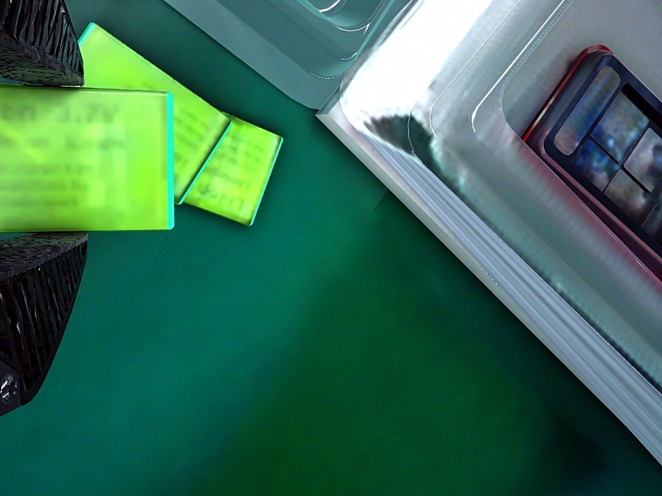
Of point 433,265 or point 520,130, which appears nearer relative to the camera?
point 520,130

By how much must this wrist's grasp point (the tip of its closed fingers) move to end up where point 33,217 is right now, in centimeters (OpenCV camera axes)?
(-0.7, 1.4, -0.7)

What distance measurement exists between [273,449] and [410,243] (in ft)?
0.320

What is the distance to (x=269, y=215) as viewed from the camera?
0.297m

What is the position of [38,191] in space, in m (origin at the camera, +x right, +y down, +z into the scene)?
(-0.069, -0.013, 0.189)

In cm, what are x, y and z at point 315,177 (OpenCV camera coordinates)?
(-0.6, -2.7, 30.2)

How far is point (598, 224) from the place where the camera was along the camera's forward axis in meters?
0.264

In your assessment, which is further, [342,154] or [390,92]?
[342,154]

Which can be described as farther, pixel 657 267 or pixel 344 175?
pixel 344 175

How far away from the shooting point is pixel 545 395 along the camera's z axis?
357 mm

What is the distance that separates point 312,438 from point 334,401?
0.055ft

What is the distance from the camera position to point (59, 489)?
0.920 feet

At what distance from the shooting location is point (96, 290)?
10.89 inches

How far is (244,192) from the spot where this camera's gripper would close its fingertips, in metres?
0.096

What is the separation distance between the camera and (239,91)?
287 millimetres

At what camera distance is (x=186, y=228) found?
0.286m

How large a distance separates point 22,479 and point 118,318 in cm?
6.4

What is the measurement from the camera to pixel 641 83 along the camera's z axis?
275mm

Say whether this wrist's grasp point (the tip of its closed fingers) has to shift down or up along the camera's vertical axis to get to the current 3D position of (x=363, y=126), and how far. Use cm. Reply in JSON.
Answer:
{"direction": "up", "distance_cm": 2.2}

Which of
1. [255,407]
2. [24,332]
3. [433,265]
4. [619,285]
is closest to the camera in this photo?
[24,332]

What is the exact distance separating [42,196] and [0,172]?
1.1 centimetres

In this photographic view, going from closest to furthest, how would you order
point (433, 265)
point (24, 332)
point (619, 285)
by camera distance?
point (24, 332) → point (619, 285) → point (433, 265)

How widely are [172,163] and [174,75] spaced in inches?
3.43

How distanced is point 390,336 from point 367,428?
39 mm

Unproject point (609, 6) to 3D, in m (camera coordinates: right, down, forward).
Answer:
(0.099, -0.086, 0.285)

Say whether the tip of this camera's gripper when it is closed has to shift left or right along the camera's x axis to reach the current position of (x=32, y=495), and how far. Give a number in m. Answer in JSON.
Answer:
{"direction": "left", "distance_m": 0.040}

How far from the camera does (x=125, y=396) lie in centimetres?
28.5
